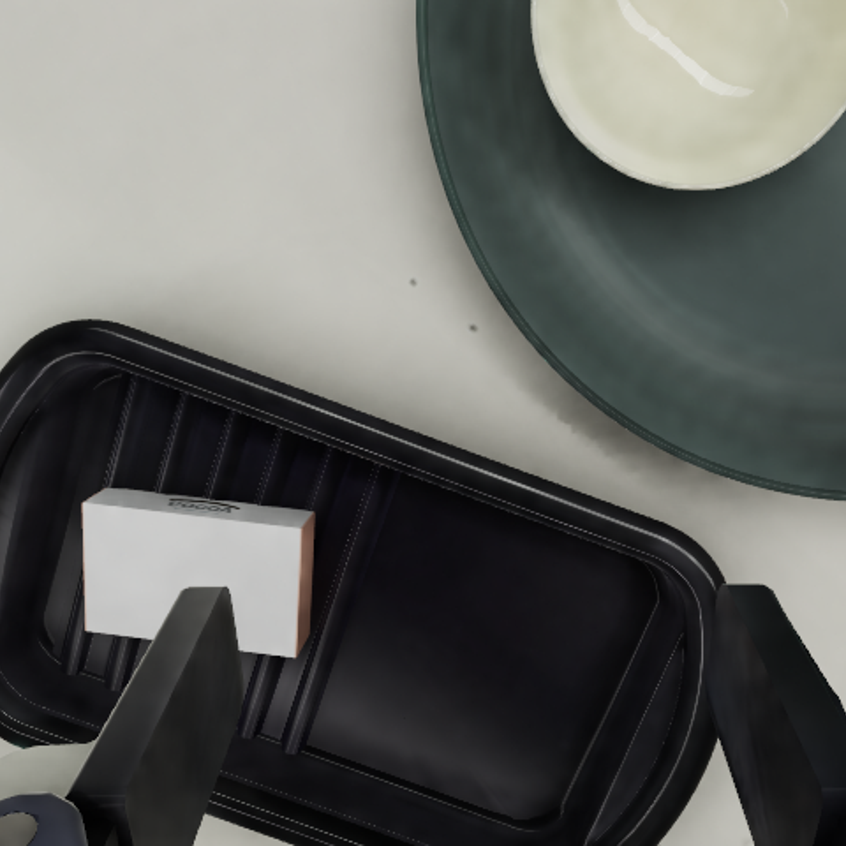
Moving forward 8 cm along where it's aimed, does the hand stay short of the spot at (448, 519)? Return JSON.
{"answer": true}
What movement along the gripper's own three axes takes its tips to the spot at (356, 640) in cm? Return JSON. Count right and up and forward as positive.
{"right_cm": -4.3, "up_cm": -10.9, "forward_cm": 13.5}
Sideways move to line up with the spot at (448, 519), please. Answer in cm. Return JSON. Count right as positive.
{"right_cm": -1.0}
